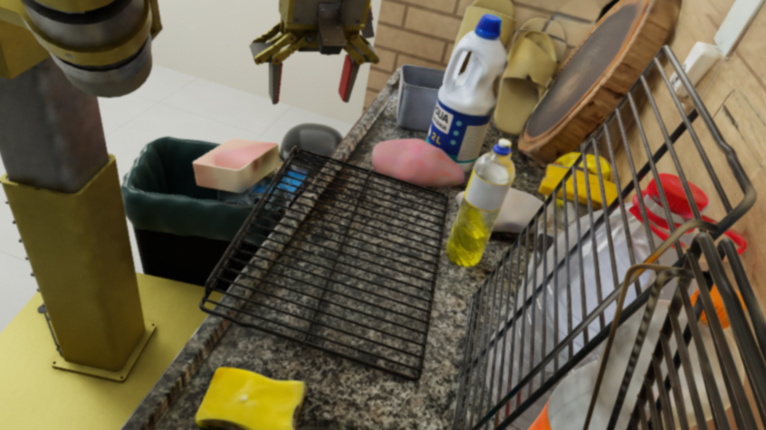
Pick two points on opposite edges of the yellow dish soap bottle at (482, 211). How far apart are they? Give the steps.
True size ≈ 5.8 cm
Edge pixels: (460, 204), (497, 217)
Size in pixels = √((497 - 460)² + (217 - 204)²) = 39 px
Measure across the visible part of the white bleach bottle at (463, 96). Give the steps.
True size ≈ 11.2 cm
Edge pixels: (440, 88), (496, 108)
Size in pixels = √((496 - 440)² + (108 - 88)²) = 59 px
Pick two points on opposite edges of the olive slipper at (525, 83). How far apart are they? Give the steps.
True size ≈ 27.0 cm
Edge pixels: (509, 134), (547, 19)
Size in pixels = √((547 - 509)² + (134 - 19)²) = 121 px
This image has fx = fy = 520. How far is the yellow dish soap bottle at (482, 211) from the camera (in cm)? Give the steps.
Depth = focal length · true size / size in pixels = 520 · 5.8 / 39 = 77.3 cm
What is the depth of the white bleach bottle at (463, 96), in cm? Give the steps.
Depth = focal length · true size / size in pixels = 520 · 11.2 / 59 = 98.7 cm
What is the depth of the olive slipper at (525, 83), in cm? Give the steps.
Depth = focal length · true size / size in pixels = 520 · 27.0 / 121 = 116.0 cm
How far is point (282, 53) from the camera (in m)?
0.587
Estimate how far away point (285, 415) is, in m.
0.571
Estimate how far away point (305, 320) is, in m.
0.681
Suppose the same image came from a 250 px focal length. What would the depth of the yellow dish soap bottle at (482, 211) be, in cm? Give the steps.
Depth = focal length · true size / size in pixels = 250 · 5.8 / 39 = 37.2 cm
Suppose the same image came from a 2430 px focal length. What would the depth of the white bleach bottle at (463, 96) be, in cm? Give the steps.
Depth = focal length · true size / size in pixels = 2430 · 11.2 / 59 = 461.3 cm
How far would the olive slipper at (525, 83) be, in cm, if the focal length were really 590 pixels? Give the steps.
Depth = focal length · true size / size in pixels = 590 · 27.0 / 121 = 131.7 cm
